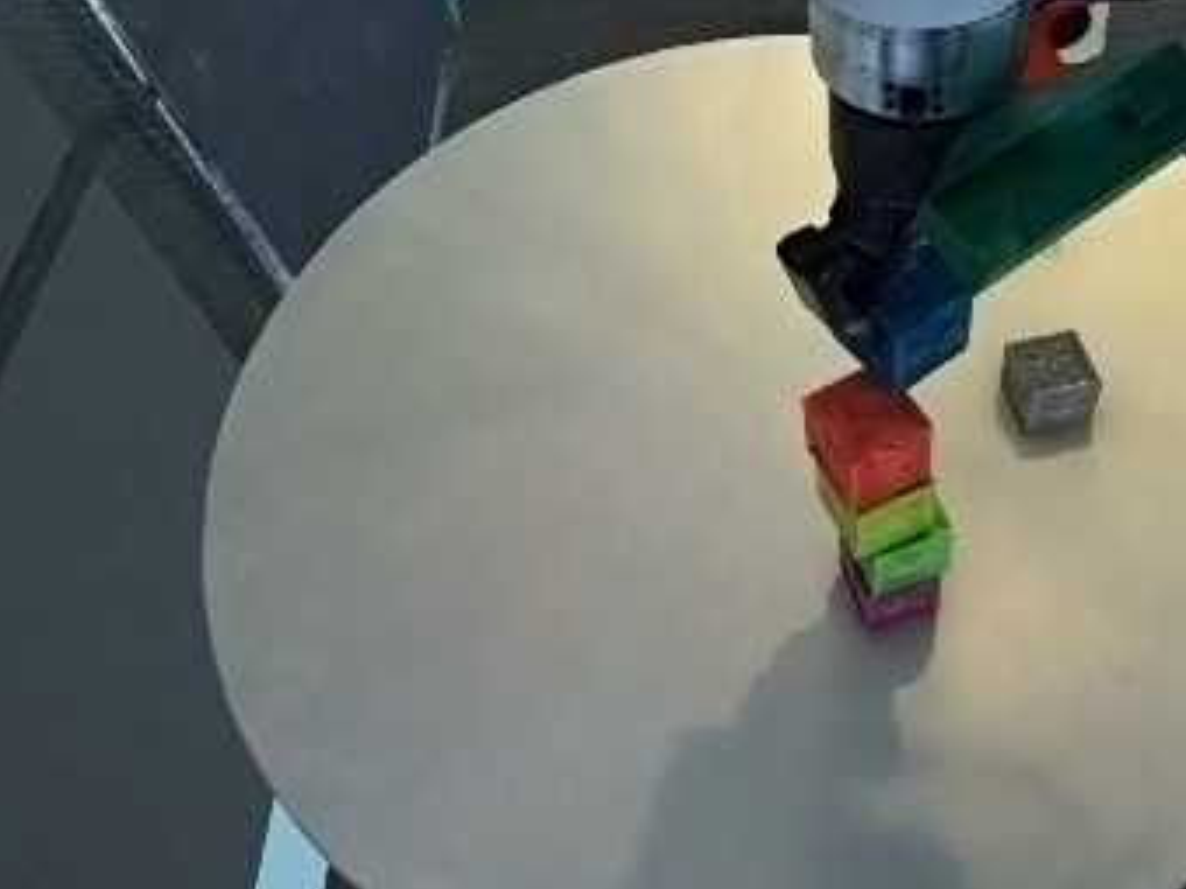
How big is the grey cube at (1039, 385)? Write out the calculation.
True size ~ 7.1 cm
Endpoints: (1004, 393), (1097, 372)
Size in the image = sqrt((1097 - 1004)**2 + (393 - 372)**2) = 95 px
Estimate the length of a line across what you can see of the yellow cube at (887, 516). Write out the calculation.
True size ~ 6.5 cm
Endpoints: (826, 509), (930, 522)
Size in the image = sqrt((930 - 826)**2 + (522 - 509)**2) = 105 px
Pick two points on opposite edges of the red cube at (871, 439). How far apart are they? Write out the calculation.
True size ~ 7.6 cm
Endpoints: (841, 378), (898, 493)
Size in the image = sqrt((898 - 841)**2 + (493 - 378)**2) = 128 px
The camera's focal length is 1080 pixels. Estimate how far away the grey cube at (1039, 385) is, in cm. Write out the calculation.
Distance = focal length * true size / size in the image = 1080 * 7.1 / 95 = 80.7 cm
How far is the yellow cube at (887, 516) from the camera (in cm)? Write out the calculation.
Distance = focal length * true size / size in the image = 1080 * 6.5 / 105 = 66.9 cm
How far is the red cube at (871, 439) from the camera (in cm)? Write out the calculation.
Distance = focal length * true size / size in the image = 1080 * 7.6 / 128 = 64.1 cm
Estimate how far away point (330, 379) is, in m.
0.930
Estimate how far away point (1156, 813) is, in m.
0.653
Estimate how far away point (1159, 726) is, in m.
0.685
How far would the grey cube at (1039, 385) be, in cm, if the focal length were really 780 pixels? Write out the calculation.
Distance = focal length * true size / size in the image = 780 * 7.1 / 95 = 58.3 cm
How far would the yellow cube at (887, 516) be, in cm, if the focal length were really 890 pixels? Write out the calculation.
Distance = focal length * true size / size in the image = 890 * 6.5 / 105 = 55.1 cm
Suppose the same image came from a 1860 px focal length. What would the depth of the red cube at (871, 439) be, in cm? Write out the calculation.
Distance = focal length * true size / size in the image = 1860 * 7.6 / 128 = 110.4 cm
